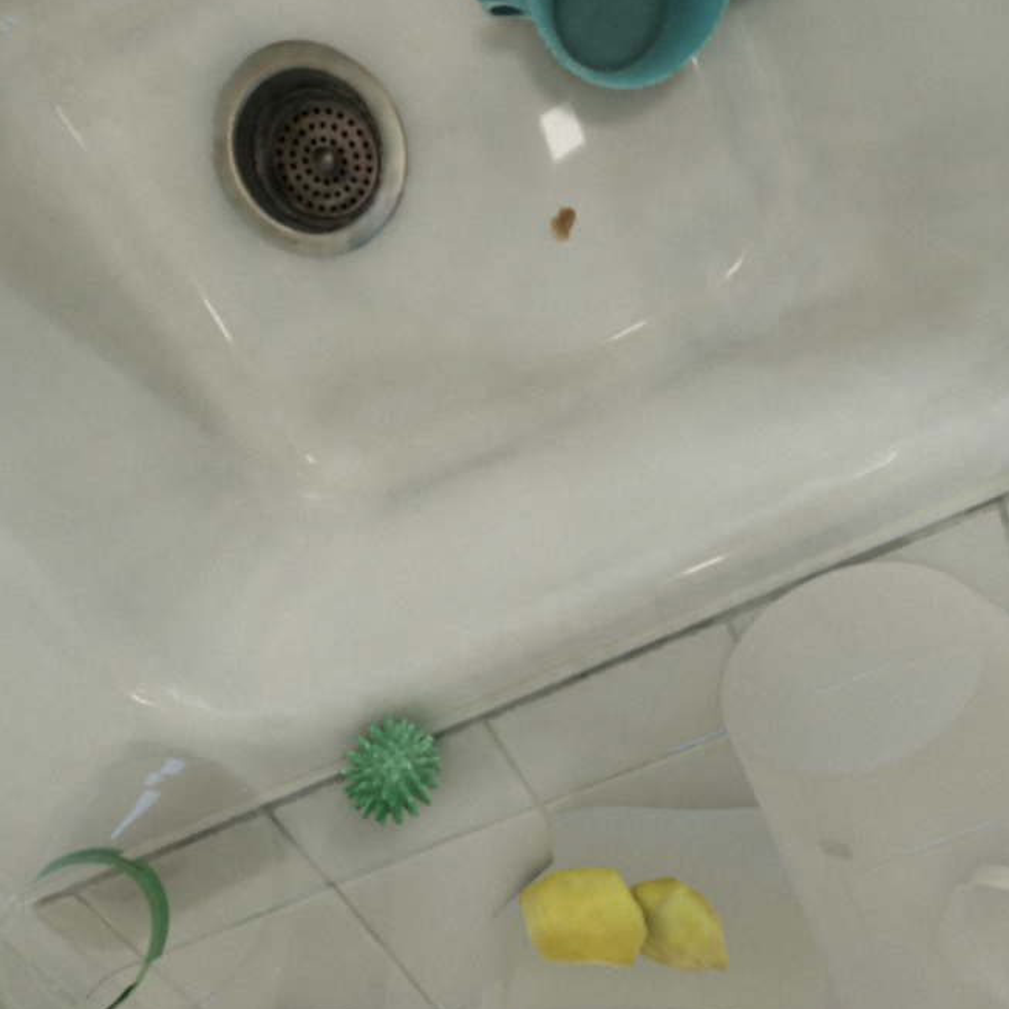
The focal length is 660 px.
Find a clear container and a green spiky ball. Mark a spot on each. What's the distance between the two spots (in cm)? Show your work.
Clear container: at (175, 849), depth ≈ 30.2 cm
Green spiky ball: at (379, 768), depth ≈ 25.9 cm
Gap in the image plane ≈ 11.5 cm
Depth gap = 30.2 - 25.9 = 4.3 cm
Total distance = √(gap in the image plane² + depth gap²) = √(11.5² + 4.3²) = 12.3 cm
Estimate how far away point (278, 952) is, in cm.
33.6
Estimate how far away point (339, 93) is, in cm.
40.3
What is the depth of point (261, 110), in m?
0.41
